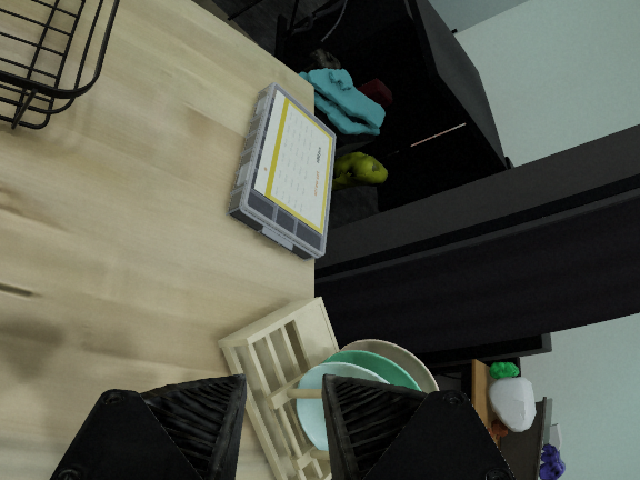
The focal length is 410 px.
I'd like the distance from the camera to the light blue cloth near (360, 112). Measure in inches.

Maybe 58.2 inches.

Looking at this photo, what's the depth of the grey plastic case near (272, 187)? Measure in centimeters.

About 44.2 centimeters from the camera.

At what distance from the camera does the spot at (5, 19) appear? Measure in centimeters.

25.8 centimeters from the camera.

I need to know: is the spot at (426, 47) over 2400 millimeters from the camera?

nope

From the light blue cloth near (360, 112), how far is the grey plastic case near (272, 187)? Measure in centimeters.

113.6 centimeters or so.

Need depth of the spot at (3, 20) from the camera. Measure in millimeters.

Its depth is about 257 millimeters.

